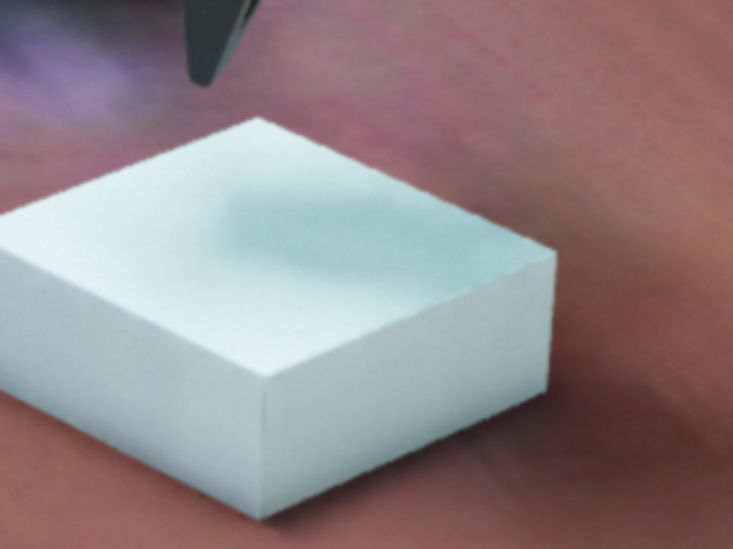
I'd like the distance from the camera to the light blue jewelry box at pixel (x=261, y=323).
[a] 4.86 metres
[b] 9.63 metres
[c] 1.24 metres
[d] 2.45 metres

c

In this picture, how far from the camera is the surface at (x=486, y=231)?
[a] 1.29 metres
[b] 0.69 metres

a

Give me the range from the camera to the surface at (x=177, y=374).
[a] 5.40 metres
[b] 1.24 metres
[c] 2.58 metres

b

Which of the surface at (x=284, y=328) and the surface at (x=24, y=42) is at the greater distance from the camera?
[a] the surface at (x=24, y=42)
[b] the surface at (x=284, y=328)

a

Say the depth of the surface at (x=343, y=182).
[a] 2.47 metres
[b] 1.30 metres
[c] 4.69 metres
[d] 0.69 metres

b

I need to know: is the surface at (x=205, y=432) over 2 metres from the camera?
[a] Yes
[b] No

b

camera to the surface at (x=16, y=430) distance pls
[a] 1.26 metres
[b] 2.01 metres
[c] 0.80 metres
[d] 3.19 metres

a

